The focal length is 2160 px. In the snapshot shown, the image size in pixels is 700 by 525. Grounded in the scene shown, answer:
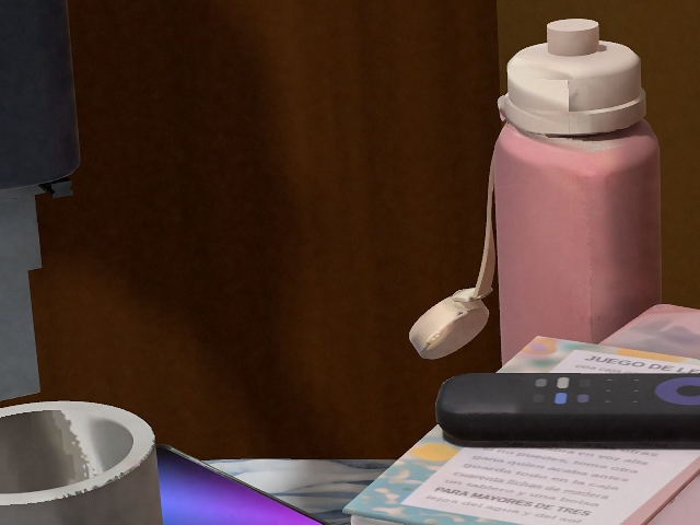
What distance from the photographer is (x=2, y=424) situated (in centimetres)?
85.8

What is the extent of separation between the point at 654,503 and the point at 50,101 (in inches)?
11.02

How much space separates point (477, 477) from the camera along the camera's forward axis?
0.85 metres

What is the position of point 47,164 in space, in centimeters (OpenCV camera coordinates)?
(-10.0, -3.2, 71.3)

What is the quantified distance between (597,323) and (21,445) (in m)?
0.29

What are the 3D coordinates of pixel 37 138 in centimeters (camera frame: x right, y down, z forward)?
(-10.3, -4.1, 70.8)

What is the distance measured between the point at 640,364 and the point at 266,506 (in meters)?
0.24

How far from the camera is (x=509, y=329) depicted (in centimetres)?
103.8

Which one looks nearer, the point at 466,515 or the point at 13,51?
the point at 13,51

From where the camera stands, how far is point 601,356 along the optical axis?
958 millimetres

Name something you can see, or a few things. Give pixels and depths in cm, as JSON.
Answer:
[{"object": "black remote", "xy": [510, 396], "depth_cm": 87.9}]

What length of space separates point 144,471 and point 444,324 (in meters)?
0.30

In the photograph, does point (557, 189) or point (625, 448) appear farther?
point (557, 189)

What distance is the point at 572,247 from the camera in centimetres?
100.0

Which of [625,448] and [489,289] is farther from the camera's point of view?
[489,289]

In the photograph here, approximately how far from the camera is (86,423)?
85.9 cm

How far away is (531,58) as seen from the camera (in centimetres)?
100.3

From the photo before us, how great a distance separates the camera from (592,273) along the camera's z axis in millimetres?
1004
